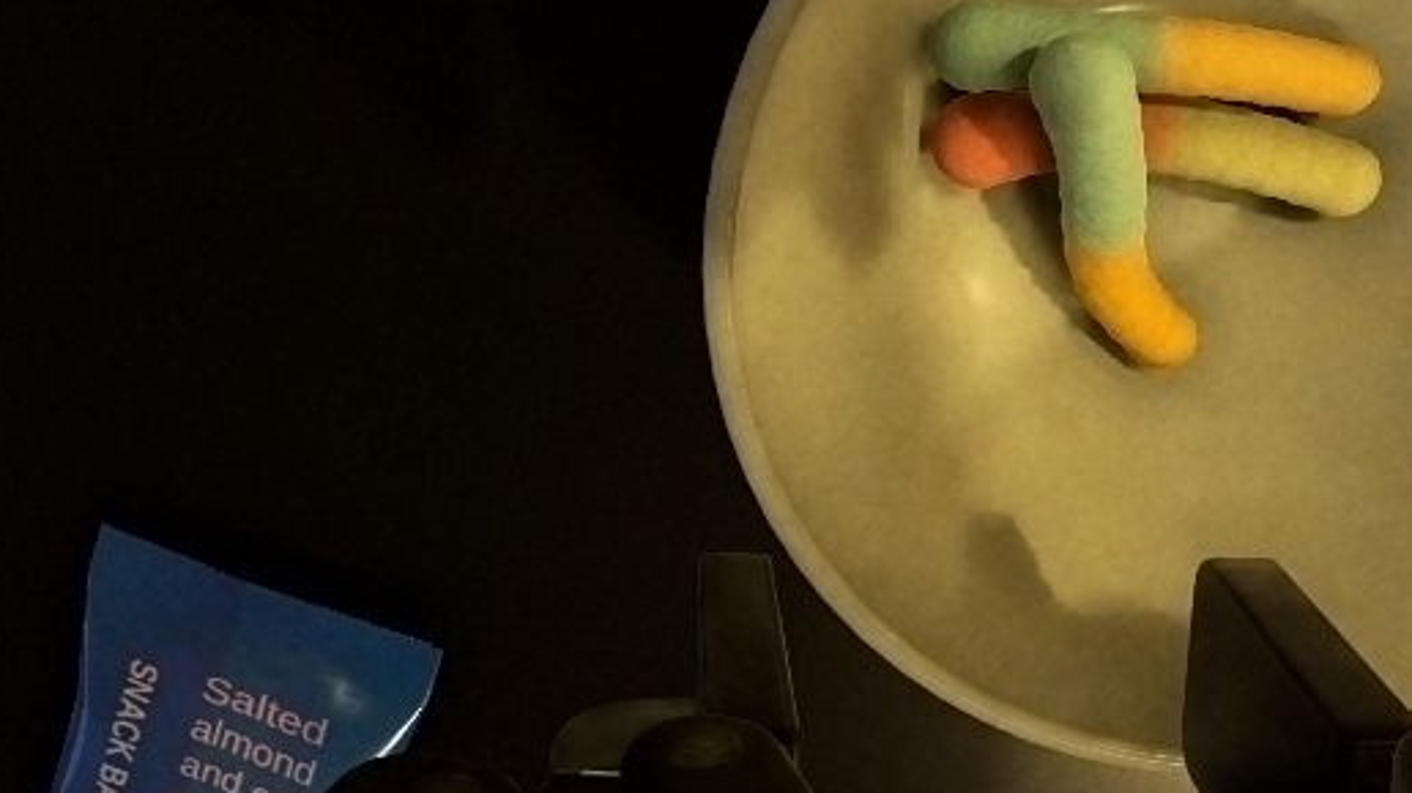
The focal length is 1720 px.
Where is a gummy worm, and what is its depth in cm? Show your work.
Location: (1205, 53)
Endpoints: (928, 42), (1378, 73)
Span in the image = √((1378 - 928)² + (73 - 42)²) = 451 px
True span ≈ 5.6 cm
Depth = focal length × true span / span in the image = 1720 × 5.6 / 451 = 21.4 cm
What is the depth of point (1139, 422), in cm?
22.9
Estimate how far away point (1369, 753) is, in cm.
13.1
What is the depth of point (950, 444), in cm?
22.0
